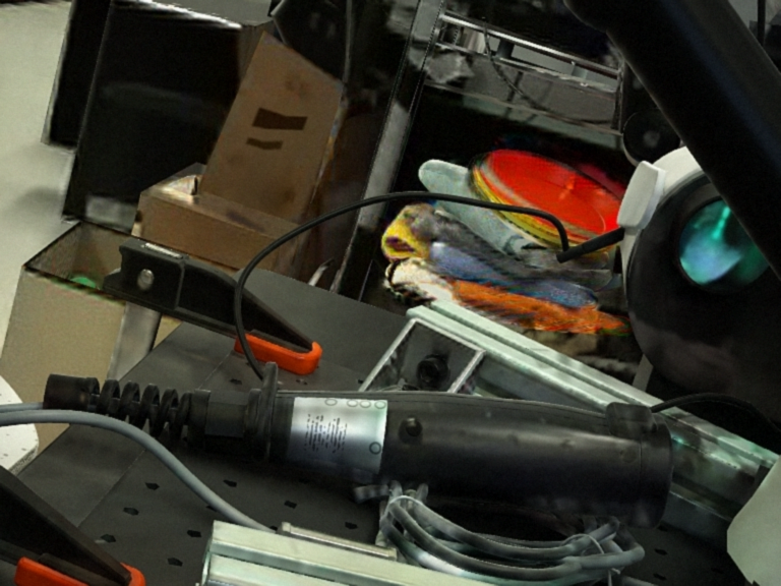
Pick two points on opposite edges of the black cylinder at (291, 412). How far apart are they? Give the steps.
Real size ~ 25.2 cm
Edges: (49, 374), (672, 472)
Size in the image = sqrt((672 - 49)**2 + (472 - 374)**2) = 631 px
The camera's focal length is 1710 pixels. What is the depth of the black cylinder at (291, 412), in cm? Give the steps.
Depth = focal length * real size / size in the image = 1710 * 25.2 / 631 = 68.3 cm
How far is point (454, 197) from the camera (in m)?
0.86
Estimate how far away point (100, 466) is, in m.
0.69
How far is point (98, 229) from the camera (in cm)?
228.2
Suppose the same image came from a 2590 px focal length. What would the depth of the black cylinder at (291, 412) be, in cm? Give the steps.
Depth = focal length * real size / size in the image = 2590 * 25.2 / 631 = 103.4 cm
